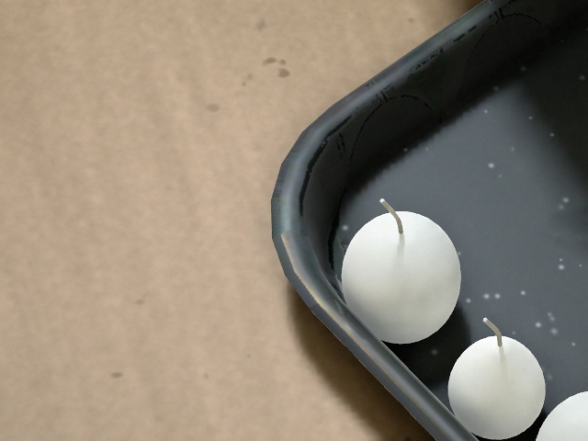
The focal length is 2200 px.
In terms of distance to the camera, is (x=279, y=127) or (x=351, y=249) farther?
(x=279, y=127)

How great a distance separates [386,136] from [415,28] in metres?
0.047

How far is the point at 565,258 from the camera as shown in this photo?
59.7cm

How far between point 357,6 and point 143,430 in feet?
0.495

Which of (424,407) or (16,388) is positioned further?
(16,388)

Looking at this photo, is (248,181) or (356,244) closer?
(356,244)

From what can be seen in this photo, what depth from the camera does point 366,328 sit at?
56.4 centimetres

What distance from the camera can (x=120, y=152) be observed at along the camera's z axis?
62.6 centimetres

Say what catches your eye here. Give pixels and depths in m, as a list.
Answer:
- round white candle (423,288): 0.559 m

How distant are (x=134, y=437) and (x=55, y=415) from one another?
22mm

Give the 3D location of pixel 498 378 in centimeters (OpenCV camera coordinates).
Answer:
(5.1, 3.9, 54.5)

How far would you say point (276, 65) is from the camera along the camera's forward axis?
2.101 ft

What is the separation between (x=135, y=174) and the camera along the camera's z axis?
2.040 ft

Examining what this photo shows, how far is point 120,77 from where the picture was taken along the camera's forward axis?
0.640 m

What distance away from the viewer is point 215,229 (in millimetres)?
611

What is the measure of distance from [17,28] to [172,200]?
0.256 ft

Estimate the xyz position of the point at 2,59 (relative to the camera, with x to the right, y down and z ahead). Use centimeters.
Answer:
(-8.6, -4.7, 64.5)

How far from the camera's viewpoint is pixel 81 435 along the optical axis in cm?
57.8
